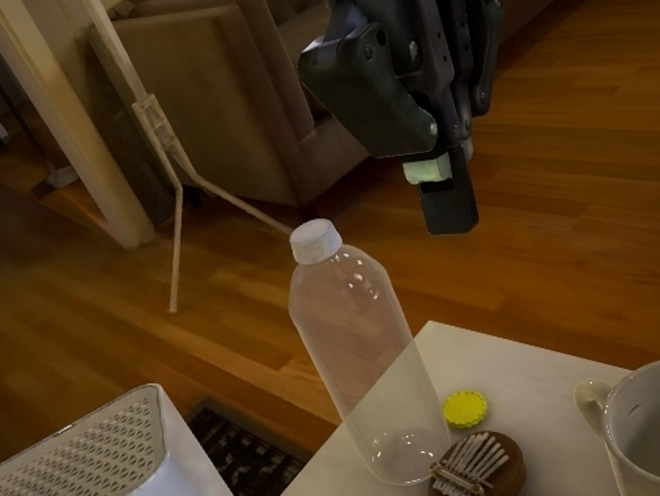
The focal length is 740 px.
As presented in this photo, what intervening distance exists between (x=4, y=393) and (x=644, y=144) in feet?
6.011

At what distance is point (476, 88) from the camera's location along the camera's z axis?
31.7cm

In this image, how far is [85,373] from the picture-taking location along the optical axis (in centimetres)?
195.7

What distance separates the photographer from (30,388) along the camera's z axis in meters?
1.999

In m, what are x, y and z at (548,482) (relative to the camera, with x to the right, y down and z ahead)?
(0.137, 0.147, 0.460)

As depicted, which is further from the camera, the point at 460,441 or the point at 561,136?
the point at 561,136

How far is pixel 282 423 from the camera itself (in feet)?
4.987

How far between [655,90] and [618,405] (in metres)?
1.929

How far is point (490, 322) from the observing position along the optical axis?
154.2cm

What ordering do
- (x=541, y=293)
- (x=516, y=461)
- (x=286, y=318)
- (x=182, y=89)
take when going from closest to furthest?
1. (x=516, y=461)
2. (x=541, y=293)
3. (x=286, y=318)
4. (x=182, y=89)

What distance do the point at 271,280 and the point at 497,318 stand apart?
0.685 m

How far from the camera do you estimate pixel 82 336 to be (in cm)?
212.4

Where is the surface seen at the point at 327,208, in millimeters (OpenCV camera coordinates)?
(-8, -118, 2216)

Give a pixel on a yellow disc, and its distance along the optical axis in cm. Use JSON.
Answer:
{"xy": [465, 405], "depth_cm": 53.1}

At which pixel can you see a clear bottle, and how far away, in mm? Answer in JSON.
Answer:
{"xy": [340, 325], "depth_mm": 413}

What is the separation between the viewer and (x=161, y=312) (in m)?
2.076

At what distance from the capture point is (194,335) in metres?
1.915

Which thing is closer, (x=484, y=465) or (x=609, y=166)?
(x=484, y=465)

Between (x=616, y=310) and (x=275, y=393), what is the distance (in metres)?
0.726
